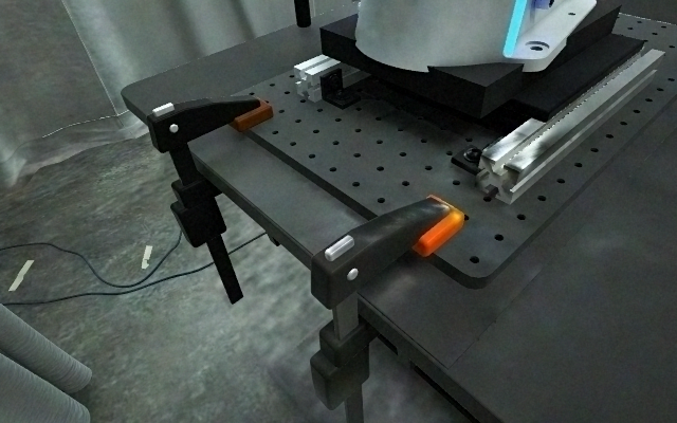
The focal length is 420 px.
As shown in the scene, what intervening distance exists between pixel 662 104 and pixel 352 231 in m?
0.322

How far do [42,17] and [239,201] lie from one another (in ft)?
5.855

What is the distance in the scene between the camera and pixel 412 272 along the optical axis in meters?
0.260

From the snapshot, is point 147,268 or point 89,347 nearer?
point 89,347

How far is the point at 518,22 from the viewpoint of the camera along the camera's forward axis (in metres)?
0.285

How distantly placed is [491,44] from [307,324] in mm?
945

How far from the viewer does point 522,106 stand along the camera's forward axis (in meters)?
0.306

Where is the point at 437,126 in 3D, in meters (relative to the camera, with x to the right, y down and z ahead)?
(0.084, -0.072, 0.357)

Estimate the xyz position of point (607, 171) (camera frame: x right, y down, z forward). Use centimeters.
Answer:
(20.2, -3.0, 31.7)

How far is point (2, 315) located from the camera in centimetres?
79.1

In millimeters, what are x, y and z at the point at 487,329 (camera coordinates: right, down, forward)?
(81, 64, 230)

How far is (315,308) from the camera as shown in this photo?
1.156 m

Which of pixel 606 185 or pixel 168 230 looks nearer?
pixel 606 185

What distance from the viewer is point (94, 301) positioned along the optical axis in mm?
1220

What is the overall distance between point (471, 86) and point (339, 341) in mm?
188

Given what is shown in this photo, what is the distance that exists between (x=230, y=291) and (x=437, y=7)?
0.353 m

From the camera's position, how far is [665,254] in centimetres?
25.9

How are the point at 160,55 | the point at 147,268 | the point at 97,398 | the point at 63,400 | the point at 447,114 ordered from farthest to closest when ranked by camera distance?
1. the point at 160,55
2. the point at 147,268
3. the point at 97,398
4. the point at 63,400
5. the point at 447,114

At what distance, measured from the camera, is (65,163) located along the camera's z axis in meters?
1.754

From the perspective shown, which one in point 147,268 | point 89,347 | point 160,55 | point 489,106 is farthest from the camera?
point 160,55

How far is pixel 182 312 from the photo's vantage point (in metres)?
1.173

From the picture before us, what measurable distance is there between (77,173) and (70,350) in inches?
33.53
